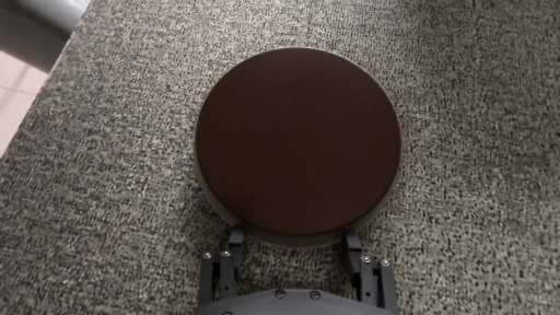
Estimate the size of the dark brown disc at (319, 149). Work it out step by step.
Physical size ≈ 14.0 cm
Opposite edges: (194, 134), (400, 160)
Size in pixels = sqrt((400 - 194)^2 + (160 - 134)^2) = 208 px
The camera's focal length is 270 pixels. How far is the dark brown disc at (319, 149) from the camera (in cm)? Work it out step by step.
Depth = focal length * physical size / size in pixels = 270 * 14.0 / 208 = 18.2 cm
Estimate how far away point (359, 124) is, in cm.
18.7
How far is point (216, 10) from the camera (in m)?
0.249
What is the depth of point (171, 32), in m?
0.241
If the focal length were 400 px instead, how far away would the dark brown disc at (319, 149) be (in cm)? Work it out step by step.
Depth = focal length * physical size / size in pixels = 400 * 14.0 / 208 = 26.9 cm
